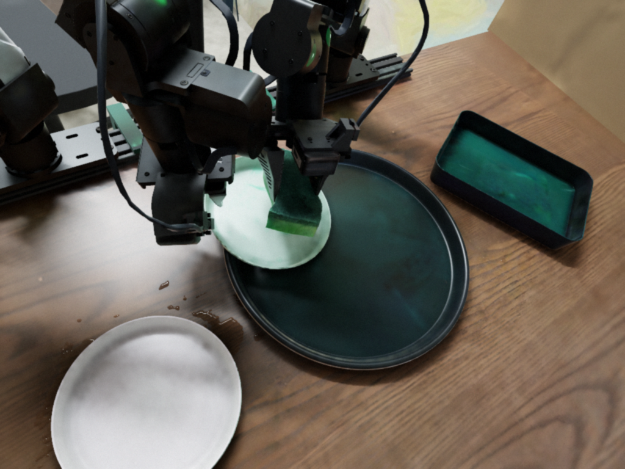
Roughly how long would you say the rectangular tray at column 542, row 198 is? Roughly is fine. Write numbers in words.
twenty-seven centimetres
How far do you reckon the rectangular tray at column 542, row 198 is from the white plate at column 189, row 389? Roughly is fine. Write numbers in words.
sixty-six centimetres
